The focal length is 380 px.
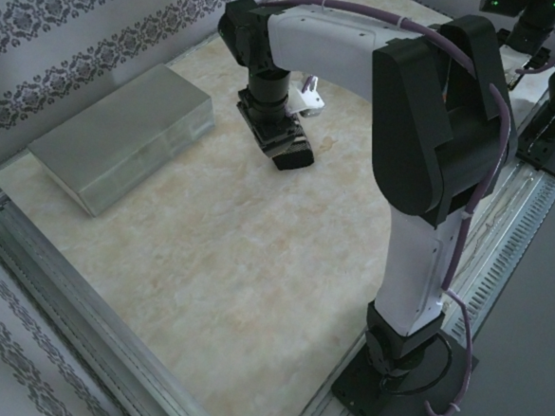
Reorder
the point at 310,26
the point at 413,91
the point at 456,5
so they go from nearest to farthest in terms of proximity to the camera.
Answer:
the point at 413,91, the point at 310,26, the point at 456,5

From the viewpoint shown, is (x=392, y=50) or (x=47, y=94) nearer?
(x=392, y=50)

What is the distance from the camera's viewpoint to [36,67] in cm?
72.1

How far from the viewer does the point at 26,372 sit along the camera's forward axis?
0.37m

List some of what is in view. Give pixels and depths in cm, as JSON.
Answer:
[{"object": "grey box", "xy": [141, 115], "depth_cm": 71.8}]

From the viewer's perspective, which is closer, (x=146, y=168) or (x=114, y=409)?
(x=114, y=409)

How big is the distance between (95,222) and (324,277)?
1.378 feet

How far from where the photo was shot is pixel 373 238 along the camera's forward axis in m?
0.69

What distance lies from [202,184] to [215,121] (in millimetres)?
165

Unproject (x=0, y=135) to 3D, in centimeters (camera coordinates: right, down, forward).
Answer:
(-53.9, -14.2, 74.1)

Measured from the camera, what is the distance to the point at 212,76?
35.43 inches

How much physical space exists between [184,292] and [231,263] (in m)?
0.09

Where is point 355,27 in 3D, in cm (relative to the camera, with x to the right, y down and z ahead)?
(6.4, -14.9, 31.9)

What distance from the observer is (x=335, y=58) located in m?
0.34

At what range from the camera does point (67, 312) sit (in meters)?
0.65

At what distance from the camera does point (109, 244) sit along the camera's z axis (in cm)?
66.6

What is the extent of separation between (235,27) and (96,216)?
41.5 cm

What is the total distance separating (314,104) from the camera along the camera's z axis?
602mm
